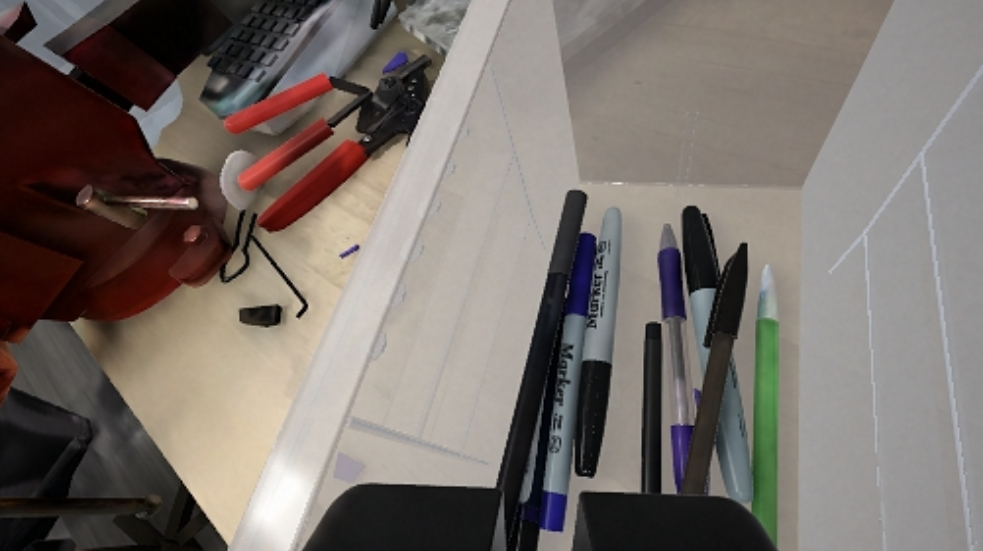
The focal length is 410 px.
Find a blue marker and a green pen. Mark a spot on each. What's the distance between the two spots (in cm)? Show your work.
Blue marker: pixel (552, 516), depth ≈ 16.4 cm
Green pen: pixel (762, 446), depth ≈ 15.9 cm
Offset across the image ≈ 8.5 cm
Depth offset = 16.4 - 15.9 = 0.5 cm
Total distance = √(offset across the image² + depth offset²) = √(8.5² + 0.5²) = 8.5 cm
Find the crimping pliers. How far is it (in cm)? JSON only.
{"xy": [301, 95], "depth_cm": 31.2}
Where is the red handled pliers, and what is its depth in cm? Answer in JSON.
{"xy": [363, 151], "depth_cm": 30.0}
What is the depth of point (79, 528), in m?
1.357
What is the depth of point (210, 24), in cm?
31.8
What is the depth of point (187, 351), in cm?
27.0
